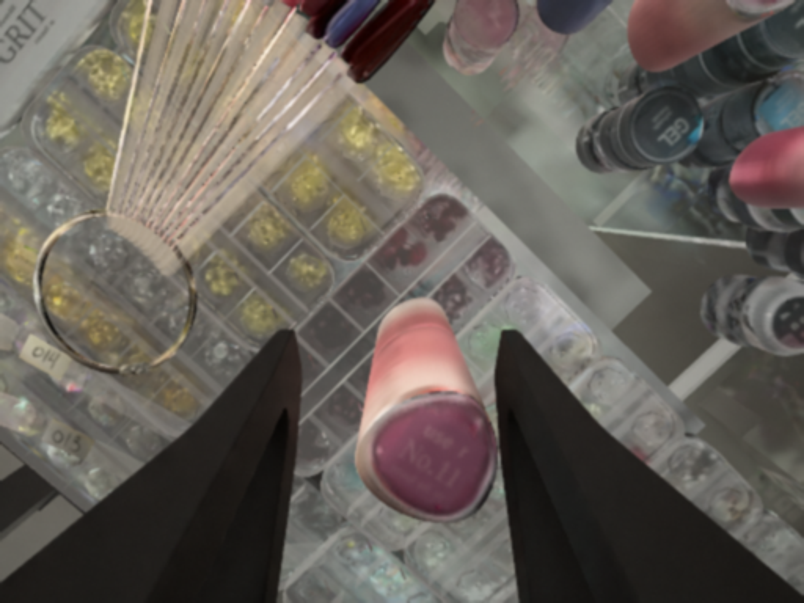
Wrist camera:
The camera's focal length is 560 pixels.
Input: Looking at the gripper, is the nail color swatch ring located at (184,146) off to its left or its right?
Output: Going by the photo, left.
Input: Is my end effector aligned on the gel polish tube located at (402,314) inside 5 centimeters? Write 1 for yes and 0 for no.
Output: 1
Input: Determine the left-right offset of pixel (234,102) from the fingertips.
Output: Should be 5.1 centimeters to the left.
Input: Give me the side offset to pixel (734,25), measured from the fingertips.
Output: My estimate is 8.1 centimeters to the right.
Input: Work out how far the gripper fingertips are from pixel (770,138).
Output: Pixel (770,138) is 14.5 centimeters away.
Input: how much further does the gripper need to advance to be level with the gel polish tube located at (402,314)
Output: It's 4.6 centimeters.
